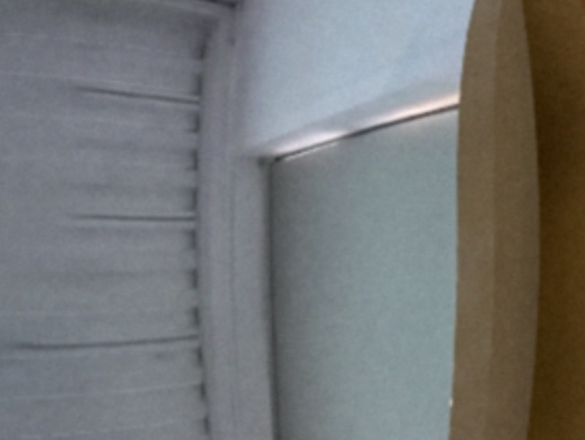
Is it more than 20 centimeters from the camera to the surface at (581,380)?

nope

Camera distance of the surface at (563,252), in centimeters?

roughly 13 centimeters

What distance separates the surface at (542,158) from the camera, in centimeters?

roughly 14 centimeters

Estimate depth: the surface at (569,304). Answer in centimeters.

roughly 13 centimeters

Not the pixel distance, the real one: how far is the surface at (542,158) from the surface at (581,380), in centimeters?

roughly 8 centimeters

